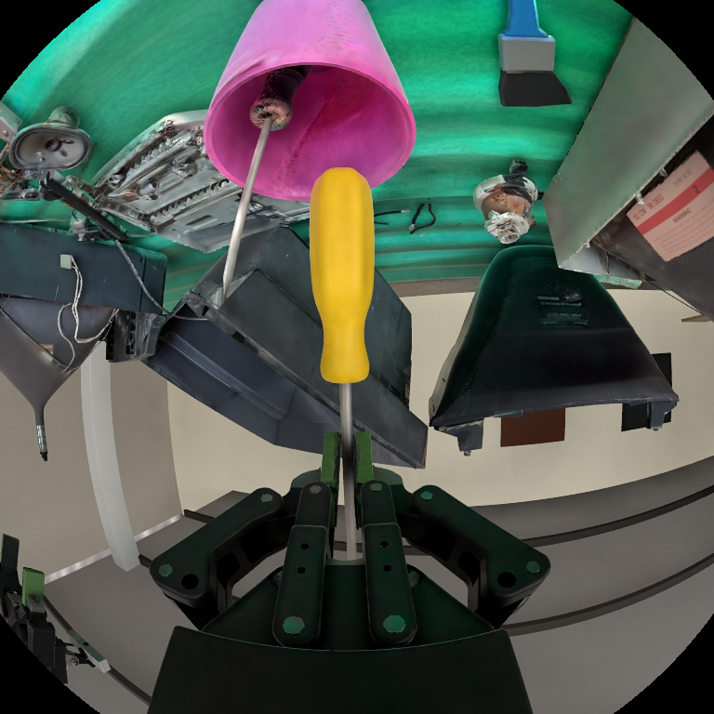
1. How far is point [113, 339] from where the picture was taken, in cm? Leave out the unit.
63.8
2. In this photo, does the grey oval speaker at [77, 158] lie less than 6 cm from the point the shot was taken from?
No
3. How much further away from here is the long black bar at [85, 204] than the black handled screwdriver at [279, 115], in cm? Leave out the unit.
8.1
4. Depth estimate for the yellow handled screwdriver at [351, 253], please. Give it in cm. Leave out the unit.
12.3
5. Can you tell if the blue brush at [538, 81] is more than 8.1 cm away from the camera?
Yes
